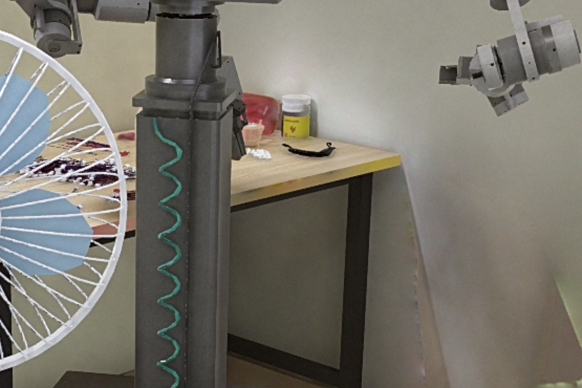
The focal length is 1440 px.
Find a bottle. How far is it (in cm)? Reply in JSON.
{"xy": [300, 122], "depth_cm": 349.7}
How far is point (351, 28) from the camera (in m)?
3.40
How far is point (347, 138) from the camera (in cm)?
347.6
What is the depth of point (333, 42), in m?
3.45
